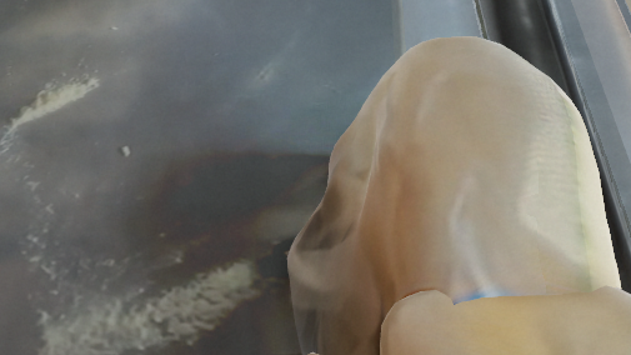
I want the one farther from the camera, point 630,235 or point 516,220. Point 630,235
I want the one farther from the camera, point 394,76 or point 545,296. Point 394,76
I want the one farther from the camera, point 445,216 or point 601,154. Point 601,154
From this vantage point, how far off is point 436,276? 38.1 cm
